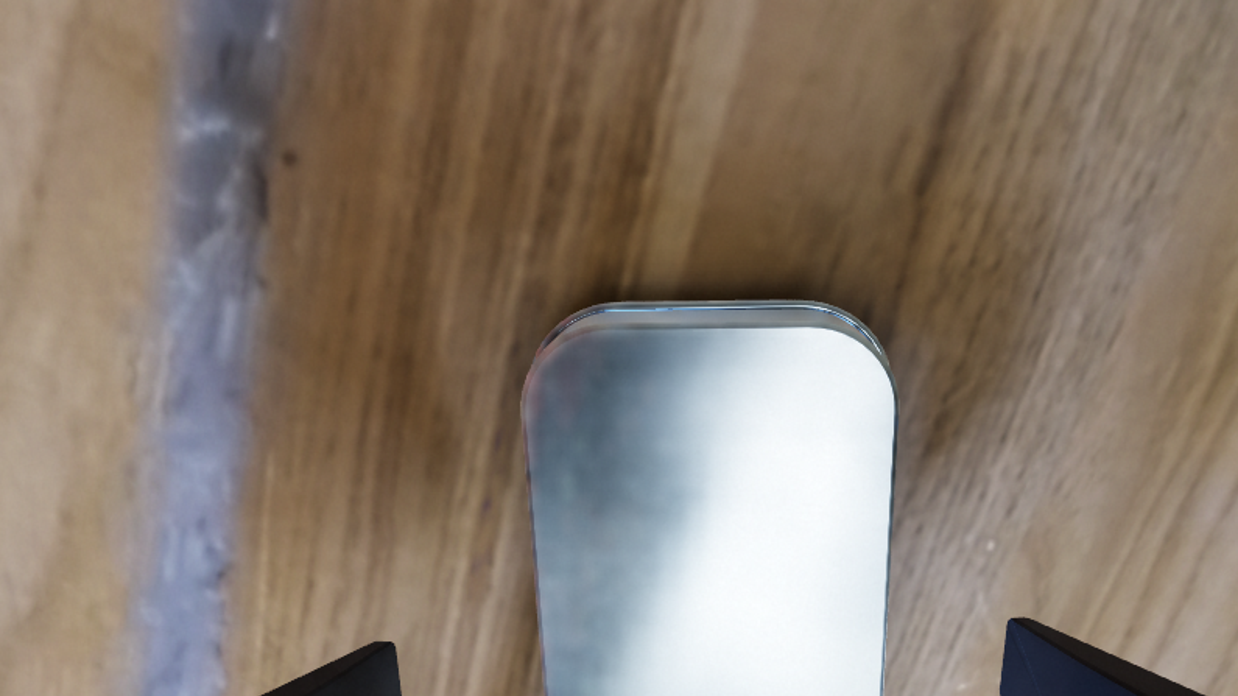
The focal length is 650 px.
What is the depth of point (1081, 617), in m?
0.135
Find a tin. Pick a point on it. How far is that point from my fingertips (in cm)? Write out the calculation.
Where the fingertips would meet: pixel (702, 668), depth ≈ 9.6 cm
Tin: pixel (726, 455), depth ≈ 10.4 cm
Ahead = object depth - fingertip depth = 10.4 - 9.6 = 0.8 cm
Right of the fingertips ≈ 0.4 cm
Down from the fingertips ≈ -3.0 cm
Straight-line distance = √(ahead² + right² + down²) = √(0.8² + 0.4² + (-3.0)²) = 3.1 cm
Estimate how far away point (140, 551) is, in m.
0.133
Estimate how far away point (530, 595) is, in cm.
13.5
